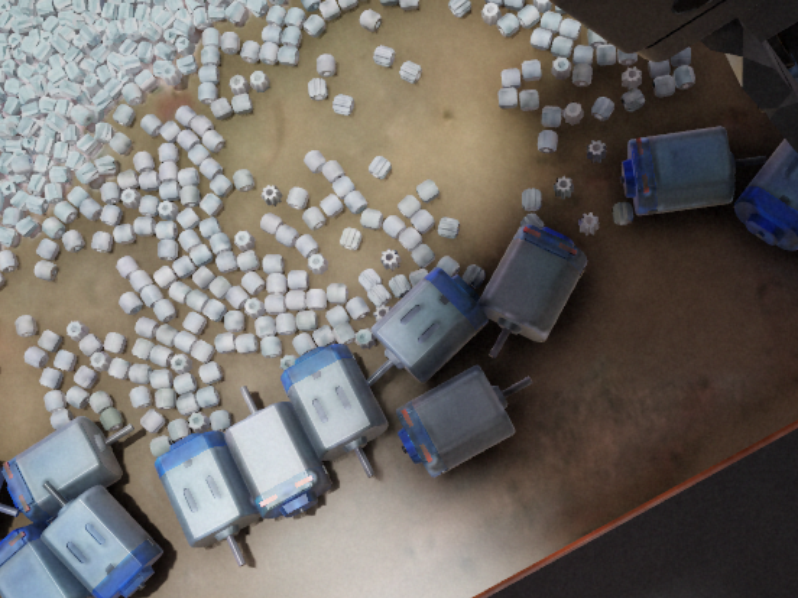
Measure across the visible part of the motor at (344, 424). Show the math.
Physical size ≈ 3.6 cm
Edge pixels: (308, 351), (371, 477)
Size in the image = √((371 − 308)² + (477 − 351)²) = 141 px
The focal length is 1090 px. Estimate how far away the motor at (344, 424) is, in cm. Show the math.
Depth = focal length × physical size ÷ size in the image = 1090 × 3.6 ÷ 141 = 27.8 cm
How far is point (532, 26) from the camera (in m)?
0.30
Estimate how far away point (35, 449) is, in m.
0.28
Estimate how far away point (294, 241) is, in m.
0.30
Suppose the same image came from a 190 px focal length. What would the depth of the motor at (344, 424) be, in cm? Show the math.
Depth = focal length × physical size ÷ size in the image = 190 × 3.6 ÷ 141 = 4.9 cm
